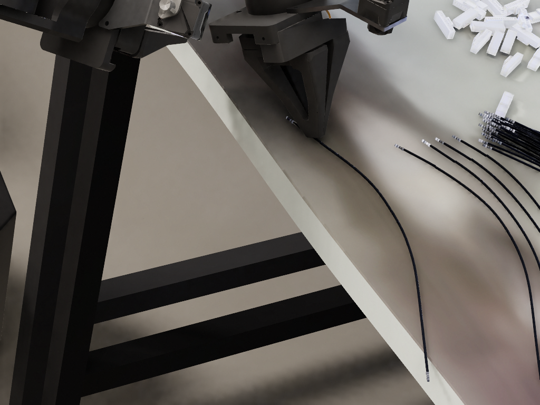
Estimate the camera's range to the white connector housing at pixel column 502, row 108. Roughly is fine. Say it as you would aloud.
one hundred twenty-six centimetres
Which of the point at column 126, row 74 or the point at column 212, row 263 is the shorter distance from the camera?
the point at column 126, row 74
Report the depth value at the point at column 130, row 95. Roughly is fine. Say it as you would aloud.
one hundred fifty centimetres
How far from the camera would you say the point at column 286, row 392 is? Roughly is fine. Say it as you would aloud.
two hundred two centimetres
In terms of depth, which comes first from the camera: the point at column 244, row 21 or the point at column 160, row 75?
the point at column 244, row 21
